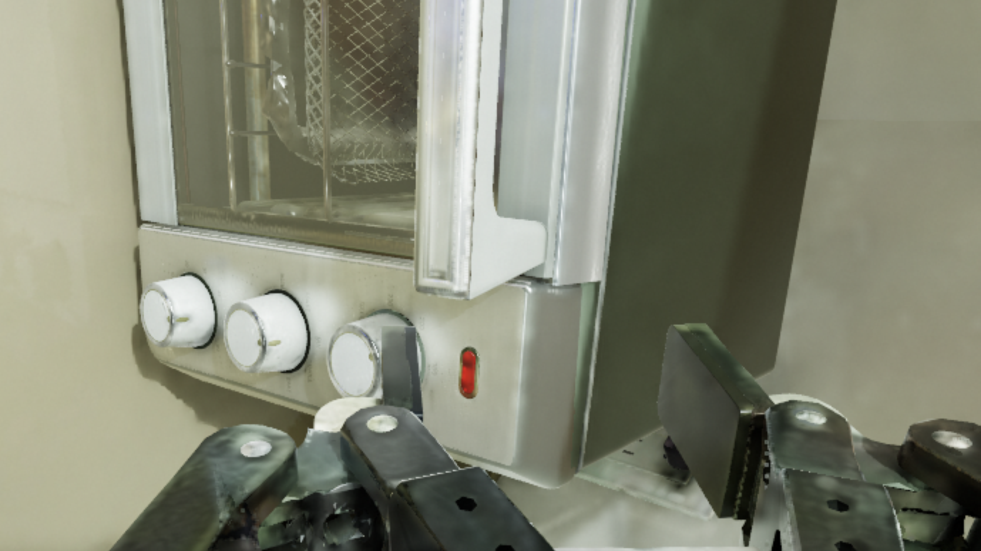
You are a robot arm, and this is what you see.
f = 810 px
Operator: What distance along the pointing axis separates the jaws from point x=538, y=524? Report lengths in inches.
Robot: around 11.8 inches
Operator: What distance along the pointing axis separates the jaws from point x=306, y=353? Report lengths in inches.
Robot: around 7.2 inches
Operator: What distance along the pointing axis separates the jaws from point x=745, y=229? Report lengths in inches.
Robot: around 9.3 inches
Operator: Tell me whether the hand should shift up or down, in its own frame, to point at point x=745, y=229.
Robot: down
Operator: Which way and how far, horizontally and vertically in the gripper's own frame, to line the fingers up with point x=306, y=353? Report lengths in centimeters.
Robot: 6.8 centimeters left, then 8.4 centimeters down
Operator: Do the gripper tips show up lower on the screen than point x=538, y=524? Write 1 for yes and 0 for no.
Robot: 0
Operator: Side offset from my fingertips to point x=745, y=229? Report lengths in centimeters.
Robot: 14.8 centimeters right
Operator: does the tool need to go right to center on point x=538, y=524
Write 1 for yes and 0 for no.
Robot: 1
